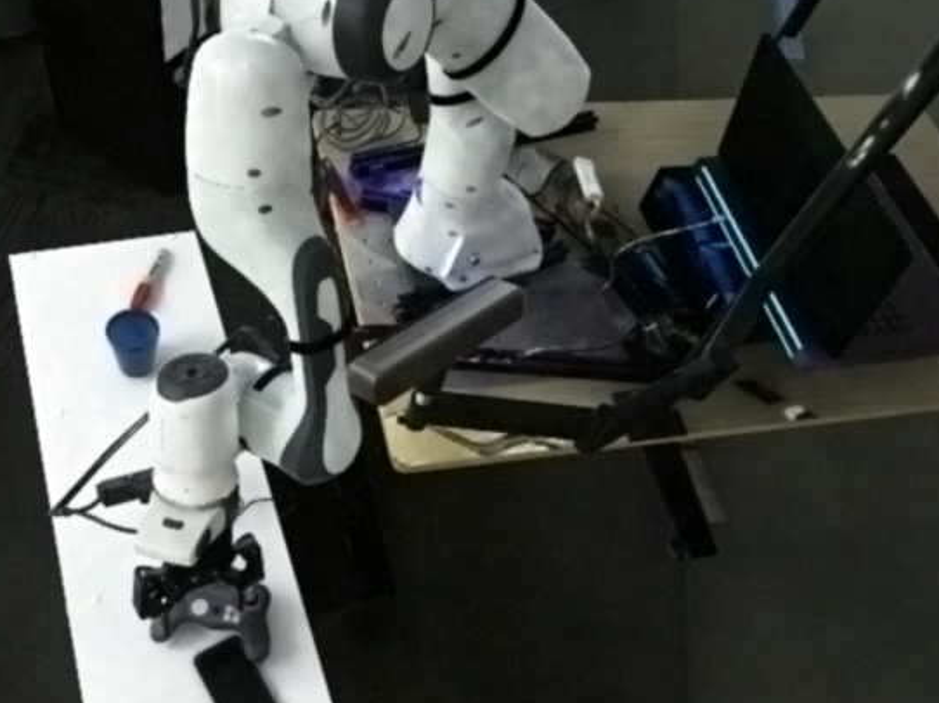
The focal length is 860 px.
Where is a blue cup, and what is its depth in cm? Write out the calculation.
Pixel: (141, 340)
Endpoints: (132, 308), (132, 377)
Apparent size = 377 − 308 = 69 px
Real size ≈ 10.1 cm
Depth = focal length × real size / apparent size = 860 × 10.1 / 69 = 125.9 cm
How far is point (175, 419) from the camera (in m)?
0.812
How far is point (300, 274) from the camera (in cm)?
76.6
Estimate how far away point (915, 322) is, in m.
1.239
